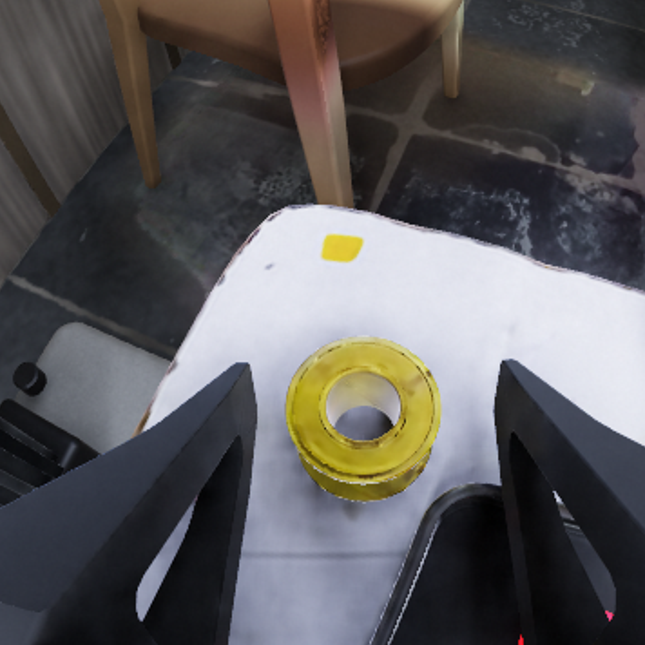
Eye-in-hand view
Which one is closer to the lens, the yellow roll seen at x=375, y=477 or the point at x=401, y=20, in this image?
the yellow roll seen at x=375, y=477

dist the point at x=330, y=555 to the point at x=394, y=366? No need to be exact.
approx. 0.04 metres

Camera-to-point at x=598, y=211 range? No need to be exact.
approx. 1.04 metres

